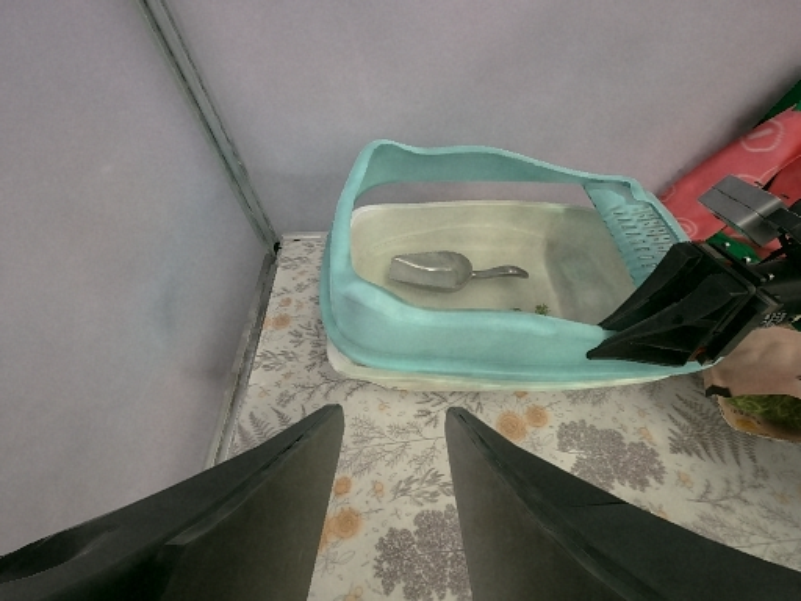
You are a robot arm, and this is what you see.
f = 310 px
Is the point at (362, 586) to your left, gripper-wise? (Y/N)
Y
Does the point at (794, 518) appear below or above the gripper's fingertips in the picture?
In the picture, the point at (794, 518) is below the gripper's fingertips.
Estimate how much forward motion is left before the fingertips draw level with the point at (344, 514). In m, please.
About 0.092 m along the axis.
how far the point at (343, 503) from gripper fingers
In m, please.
0.362 m in a straight line.
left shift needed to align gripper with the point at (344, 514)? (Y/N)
Y
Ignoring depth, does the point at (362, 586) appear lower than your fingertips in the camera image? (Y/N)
Y.
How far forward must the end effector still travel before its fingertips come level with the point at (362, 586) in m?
About 0.032 m along the axis.
